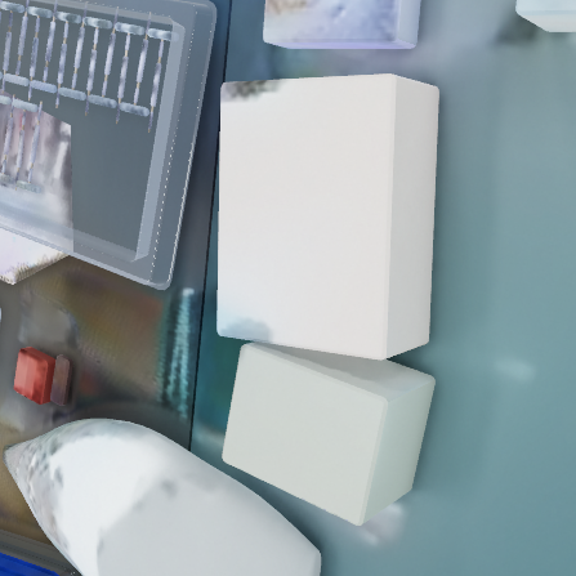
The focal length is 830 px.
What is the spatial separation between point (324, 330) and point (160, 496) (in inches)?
7.75

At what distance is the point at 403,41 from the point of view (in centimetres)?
52.1

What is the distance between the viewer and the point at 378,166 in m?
0.486

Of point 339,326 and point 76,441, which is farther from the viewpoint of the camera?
point 76,441

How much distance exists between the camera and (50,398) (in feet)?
2.459

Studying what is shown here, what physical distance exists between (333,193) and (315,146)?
32 mm

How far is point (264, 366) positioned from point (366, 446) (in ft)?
0.279

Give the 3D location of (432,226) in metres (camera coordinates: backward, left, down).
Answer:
(-0.538, -0.095, -0.041)

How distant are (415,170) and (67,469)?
38.0 centimetres

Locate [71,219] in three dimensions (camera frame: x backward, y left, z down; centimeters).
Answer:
(-72.2, 18.8, -6.0)

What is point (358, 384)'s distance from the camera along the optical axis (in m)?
0.508

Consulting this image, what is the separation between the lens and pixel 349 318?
19.95 inches

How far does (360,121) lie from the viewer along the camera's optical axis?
490mm

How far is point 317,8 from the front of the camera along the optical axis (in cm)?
53.9

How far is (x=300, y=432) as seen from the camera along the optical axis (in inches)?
20.72

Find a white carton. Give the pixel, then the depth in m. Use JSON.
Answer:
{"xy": [299, 230], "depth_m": 0.521}
